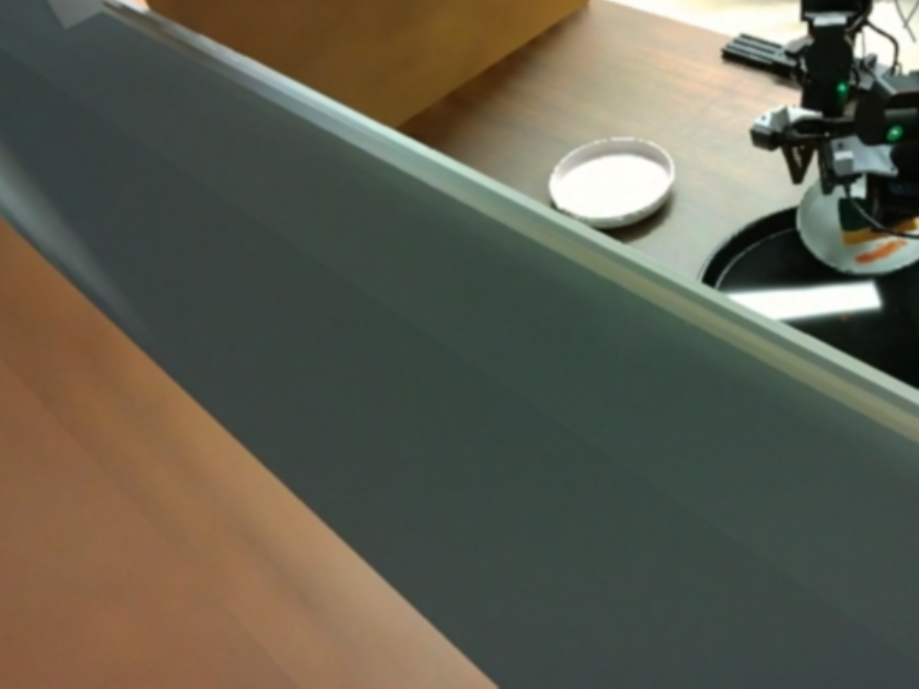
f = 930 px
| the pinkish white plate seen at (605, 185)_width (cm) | 18 |
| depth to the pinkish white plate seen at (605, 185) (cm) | 138 |
